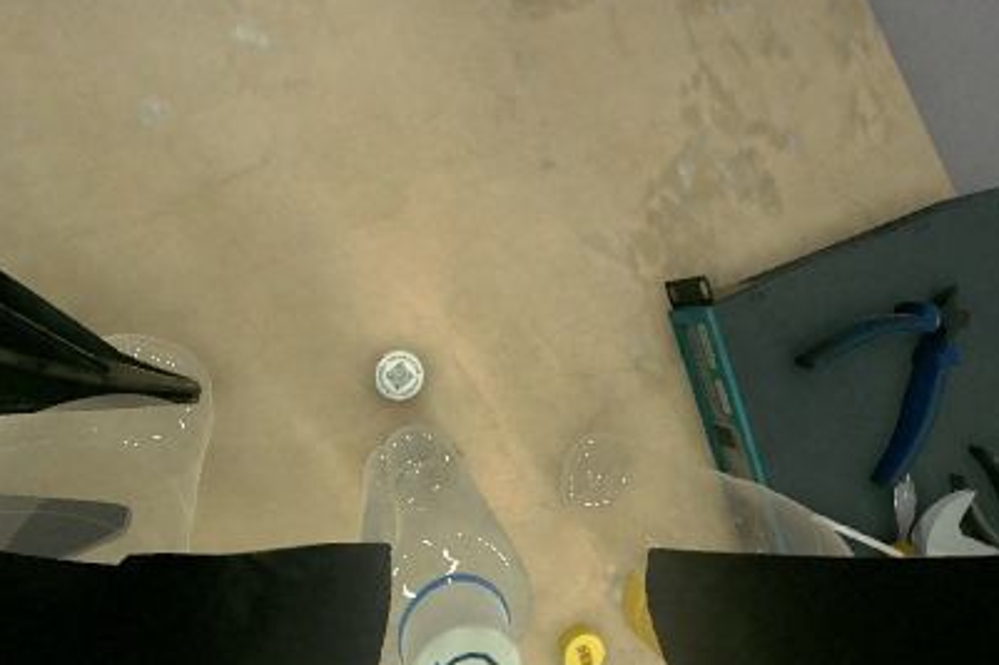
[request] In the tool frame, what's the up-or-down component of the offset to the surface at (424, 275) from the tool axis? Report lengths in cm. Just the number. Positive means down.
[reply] -0.7
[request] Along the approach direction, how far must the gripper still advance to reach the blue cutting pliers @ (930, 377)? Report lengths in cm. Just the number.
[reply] 22.1
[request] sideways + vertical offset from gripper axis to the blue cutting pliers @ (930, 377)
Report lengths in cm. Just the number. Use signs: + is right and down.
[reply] (29.8, 6.6)
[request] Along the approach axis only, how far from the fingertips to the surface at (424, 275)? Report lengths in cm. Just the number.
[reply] 21.8
